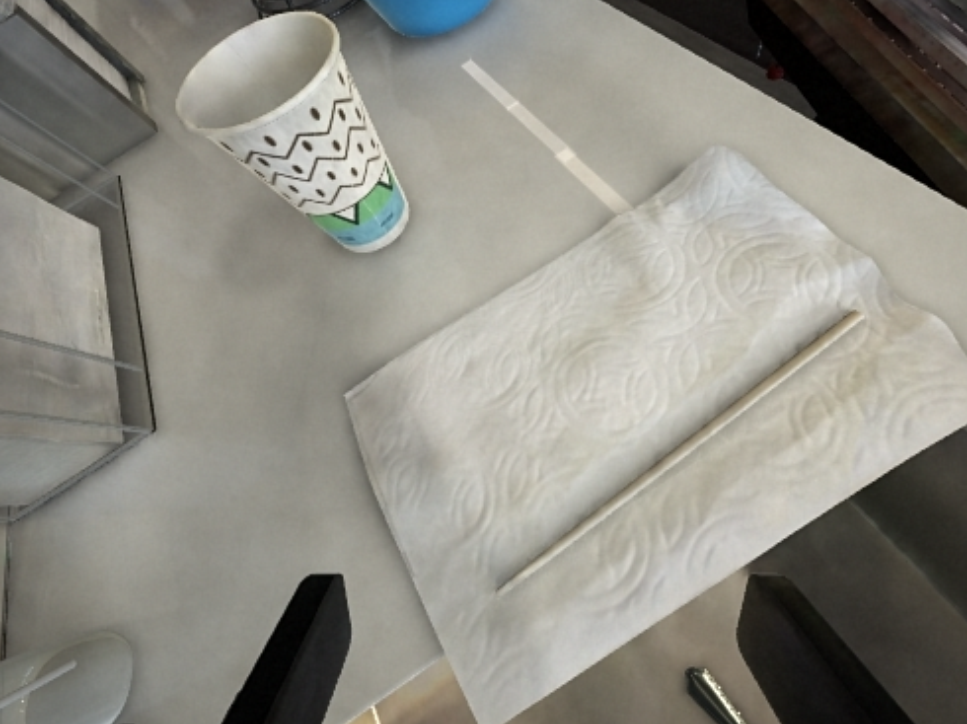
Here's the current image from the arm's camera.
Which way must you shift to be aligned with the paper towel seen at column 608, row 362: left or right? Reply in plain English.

Right, as far as I can tell.

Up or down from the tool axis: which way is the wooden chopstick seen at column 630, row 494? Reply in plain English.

Shift down.

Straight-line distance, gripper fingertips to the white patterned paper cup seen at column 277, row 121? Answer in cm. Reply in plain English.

It measures 20.0 cm.

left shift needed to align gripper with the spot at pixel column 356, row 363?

Yep.

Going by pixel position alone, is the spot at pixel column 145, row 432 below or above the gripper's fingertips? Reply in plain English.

In the image, the spot at pixel column 145, row 432 is above the gripper's fingertips.

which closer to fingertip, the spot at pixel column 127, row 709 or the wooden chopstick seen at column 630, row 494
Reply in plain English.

Closest is the wooden chopstick.

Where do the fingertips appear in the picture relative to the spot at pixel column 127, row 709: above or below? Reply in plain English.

The fingertips appear above the spot at pixel column 127, row 709 in the picture.

